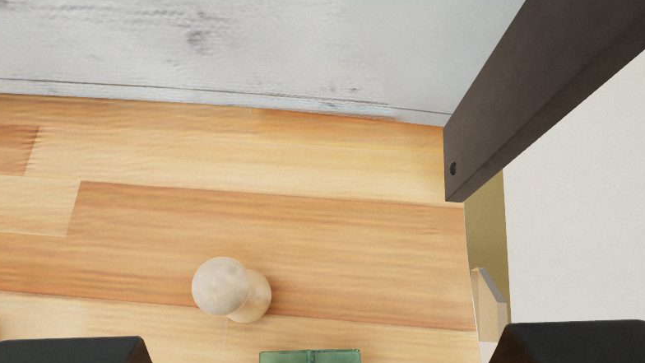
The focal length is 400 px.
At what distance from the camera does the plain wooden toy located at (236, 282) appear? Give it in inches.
5.2 inches

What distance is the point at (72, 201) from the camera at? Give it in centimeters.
20.1 centimeters

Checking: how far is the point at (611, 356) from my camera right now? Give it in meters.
0.046 meters

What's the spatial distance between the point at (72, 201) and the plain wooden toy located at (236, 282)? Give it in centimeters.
12.4 centimeters

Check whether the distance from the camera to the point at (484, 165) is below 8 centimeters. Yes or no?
no

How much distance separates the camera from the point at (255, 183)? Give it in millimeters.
206 millimeters

